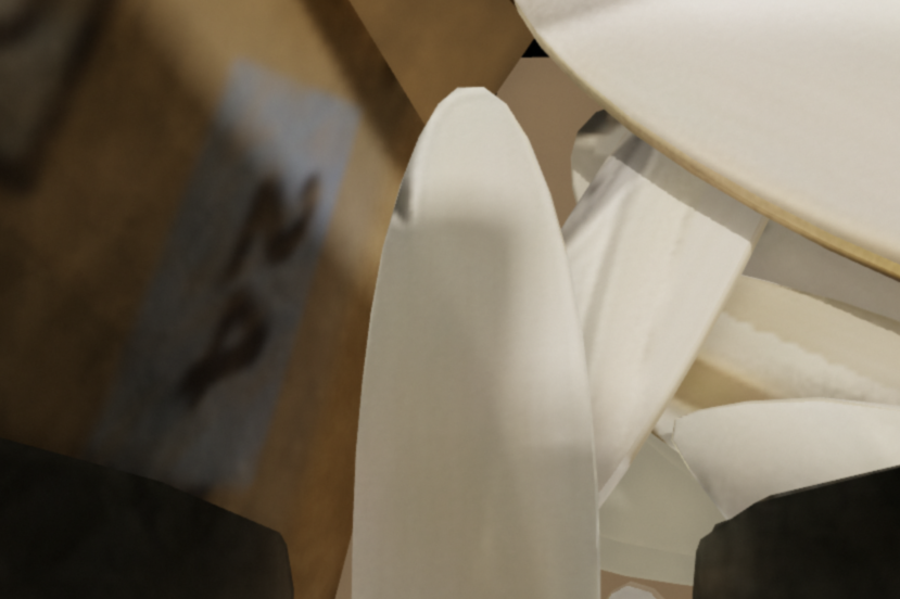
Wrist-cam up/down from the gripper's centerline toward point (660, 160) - up
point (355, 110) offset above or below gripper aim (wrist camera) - up 3.7 cm
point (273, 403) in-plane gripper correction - left 2.9 cm, then up 0.1 cm
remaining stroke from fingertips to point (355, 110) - 4.5 cm
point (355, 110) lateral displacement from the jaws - left 2.0 cm
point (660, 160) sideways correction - right 2.2 cm
